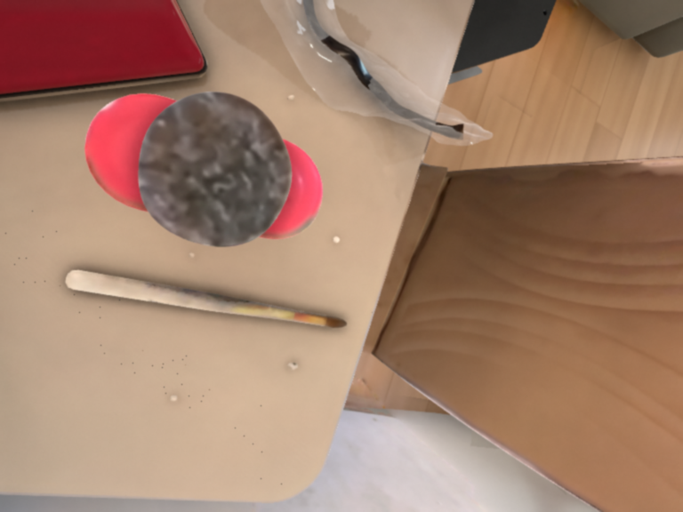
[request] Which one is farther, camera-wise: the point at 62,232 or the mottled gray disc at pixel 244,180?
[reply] The point at 62,232
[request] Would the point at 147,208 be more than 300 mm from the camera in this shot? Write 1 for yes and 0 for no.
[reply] 0
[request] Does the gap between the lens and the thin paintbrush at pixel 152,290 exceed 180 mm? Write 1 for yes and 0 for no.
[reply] 1
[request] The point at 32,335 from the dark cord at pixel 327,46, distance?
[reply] 292 mm
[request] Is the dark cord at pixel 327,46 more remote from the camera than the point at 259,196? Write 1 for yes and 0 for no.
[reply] 1
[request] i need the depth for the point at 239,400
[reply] 292 mm
